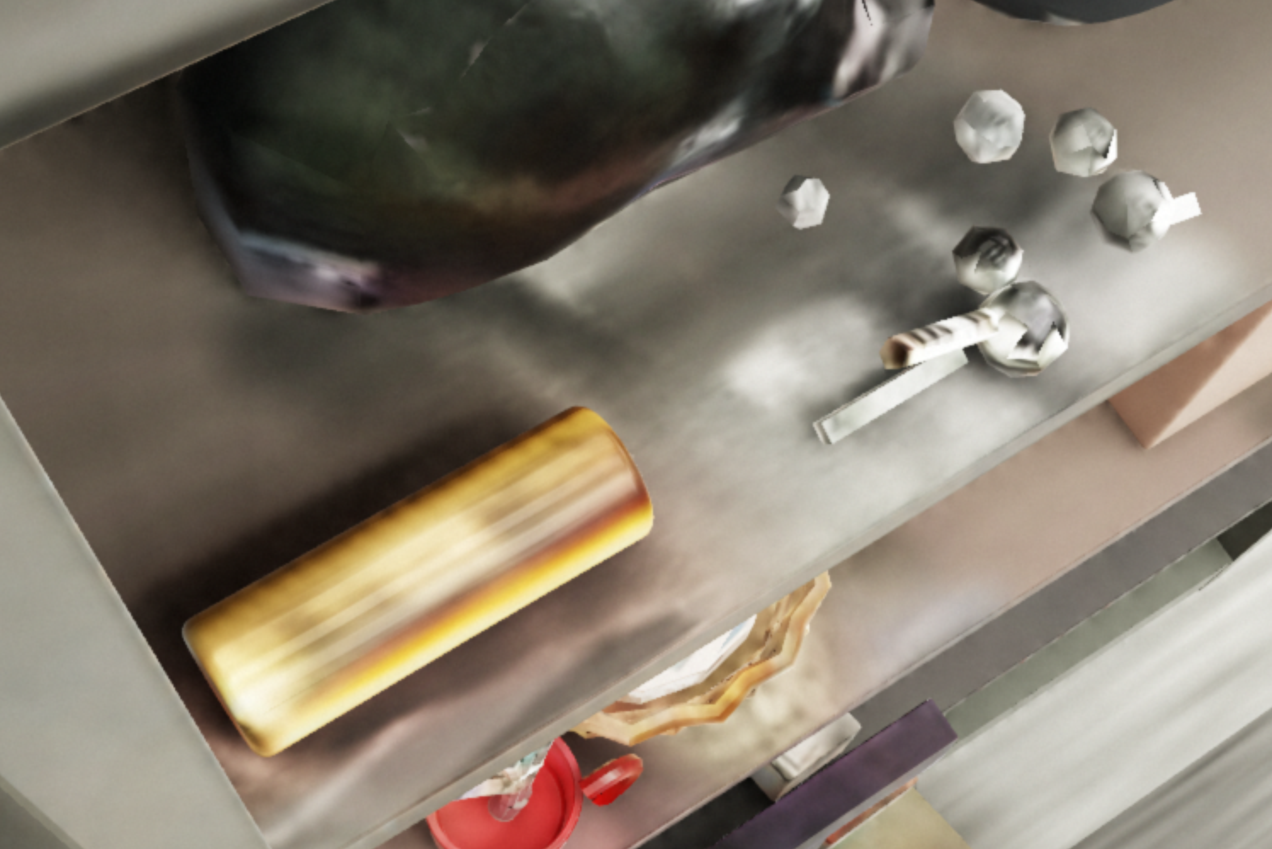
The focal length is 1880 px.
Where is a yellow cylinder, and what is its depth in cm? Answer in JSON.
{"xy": [422, 584], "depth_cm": 46.8}
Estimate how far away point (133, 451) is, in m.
0.51
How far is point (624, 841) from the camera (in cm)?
86.4
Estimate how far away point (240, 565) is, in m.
0.50
